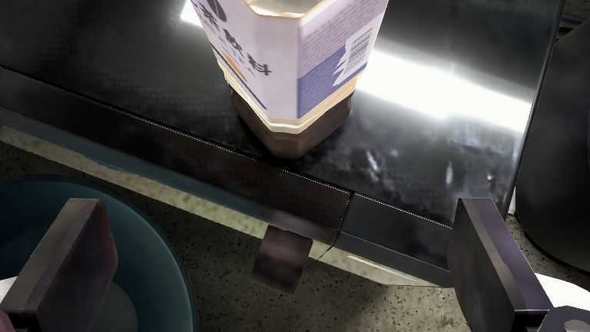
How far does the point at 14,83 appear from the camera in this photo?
0.31 meters

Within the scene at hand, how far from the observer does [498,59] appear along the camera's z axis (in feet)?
1.04

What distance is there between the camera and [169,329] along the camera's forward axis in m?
0.52

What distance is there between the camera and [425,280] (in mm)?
302

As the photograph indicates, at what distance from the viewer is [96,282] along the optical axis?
0.12m

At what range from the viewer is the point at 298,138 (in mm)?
258

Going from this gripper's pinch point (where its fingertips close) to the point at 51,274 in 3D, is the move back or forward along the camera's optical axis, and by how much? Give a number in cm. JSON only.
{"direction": "back", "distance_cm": 4.1}

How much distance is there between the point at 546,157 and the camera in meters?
0.50

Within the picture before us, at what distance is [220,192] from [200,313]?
0.968ft

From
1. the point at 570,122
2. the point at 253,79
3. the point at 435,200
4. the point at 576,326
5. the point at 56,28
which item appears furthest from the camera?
the point at 570,122

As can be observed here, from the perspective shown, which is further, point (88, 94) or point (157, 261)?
point (157, 261)

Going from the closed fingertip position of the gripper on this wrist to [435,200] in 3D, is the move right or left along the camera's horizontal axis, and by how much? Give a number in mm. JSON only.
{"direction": "right", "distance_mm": 87}

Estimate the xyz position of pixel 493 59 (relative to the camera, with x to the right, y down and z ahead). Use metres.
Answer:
(0.126, -0.067, 0.317)

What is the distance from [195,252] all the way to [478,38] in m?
0.38

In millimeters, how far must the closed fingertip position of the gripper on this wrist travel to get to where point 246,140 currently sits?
171

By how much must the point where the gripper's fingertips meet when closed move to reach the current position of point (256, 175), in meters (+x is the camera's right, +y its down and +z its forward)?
(-0.020, -0.003, 0.161)

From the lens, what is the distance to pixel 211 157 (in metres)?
0.30

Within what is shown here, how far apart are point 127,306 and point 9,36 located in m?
0.33

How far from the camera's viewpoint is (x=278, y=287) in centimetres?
32.0

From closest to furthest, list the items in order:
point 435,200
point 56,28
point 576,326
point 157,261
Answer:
point 576,326, point 435,200, point 56,28, point 157,261

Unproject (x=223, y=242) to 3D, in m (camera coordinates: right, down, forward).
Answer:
(-0.081, 0.087, 0.568)

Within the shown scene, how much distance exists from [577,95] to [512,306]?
17.66 inches

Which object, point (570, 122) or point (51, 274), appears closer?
point (51, 274)

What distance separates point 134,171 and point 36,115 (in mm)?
68

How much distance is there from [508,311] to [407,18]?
263 millimetres

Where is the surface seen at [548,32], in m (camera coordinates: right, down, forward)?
(0.163, -0.085, 0.321)

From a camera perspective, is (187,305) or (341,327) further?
(341,327)
